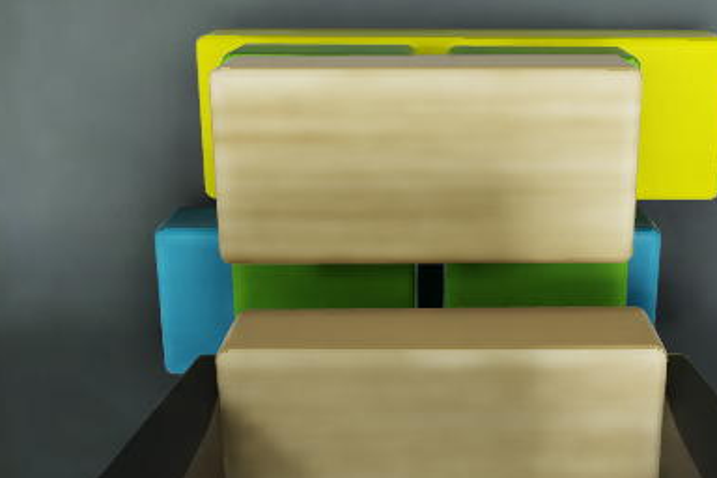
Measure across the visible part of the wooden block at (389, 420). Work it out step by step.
Actual span ≈ 5.5 cm
Opposite edges: (222, 422), (662, 419)
Apparent span = sqrt((662 - 222)^2 + (422 - 419)^2) = 440 px
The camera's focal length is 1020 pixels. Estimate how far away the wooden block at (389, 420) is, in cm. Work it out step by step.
Depth = focal length * actual span / apparent span = 1020 * 5.5 / 440 = 12.8 cm
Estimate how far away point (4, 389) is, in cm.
19.4
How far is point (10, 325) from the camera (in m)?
0.19
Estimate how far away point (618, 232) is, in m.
0.14
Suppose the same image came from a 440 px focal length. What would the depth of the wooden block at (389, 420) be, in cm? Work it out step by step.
Depth = focal length * actual span / apparent span = 440 * 5.5 / 440 = 5.5 cm
